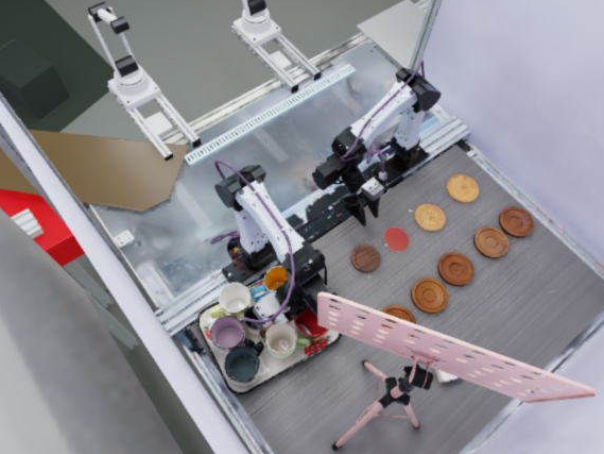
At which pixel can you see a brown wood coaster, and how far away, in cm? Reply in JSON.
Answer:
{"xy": [516, 224], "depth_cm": 152.9}

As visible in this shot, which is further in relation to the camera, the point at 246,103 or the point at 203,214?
the point at 246,103

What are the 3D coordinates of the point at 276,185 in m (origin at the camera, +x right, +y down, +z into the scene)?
(-0.084, -0.136, 1.559)

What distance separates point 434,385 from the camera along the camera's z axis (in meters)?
1.286

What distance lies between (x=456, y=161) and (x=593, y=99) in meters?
0.457

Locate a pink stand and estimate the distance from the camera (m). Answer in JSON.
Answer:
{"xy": [340, 318], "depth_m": 0.794}

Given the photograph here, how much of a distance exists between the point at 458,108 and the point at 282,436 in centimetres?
124.6

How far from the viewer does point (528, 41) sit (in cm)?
134.8

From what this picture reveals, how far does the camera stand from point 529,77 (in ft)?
4.608

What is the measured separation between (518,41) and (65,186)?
1.277 meters

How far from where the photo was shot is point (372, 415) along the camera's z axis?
3.352 ft

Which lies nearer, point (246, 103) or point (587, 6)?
point (587, 6)

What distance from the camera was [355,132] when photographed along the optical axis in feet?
4.007

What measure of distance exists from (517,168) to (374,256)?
24.58 inches

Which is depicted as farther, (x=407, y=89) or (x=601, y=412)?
(x=407, y=89)

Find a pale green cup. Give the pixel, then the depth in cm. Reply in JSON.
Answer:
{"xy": [240, 296], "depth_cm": 134.5}

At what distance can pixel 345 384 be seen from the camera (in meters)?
1.277

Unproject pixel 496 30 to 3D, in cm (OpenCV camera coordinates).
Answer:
(57.6, -58.3, 141.1)

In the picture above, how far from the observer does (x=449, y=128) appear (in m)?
1.712

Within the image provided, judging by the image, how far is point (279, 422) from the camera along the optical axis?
1.224 metres

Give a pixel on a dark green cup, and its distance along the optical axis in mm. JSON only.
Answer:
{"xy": [248, 363], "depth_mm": 1281}
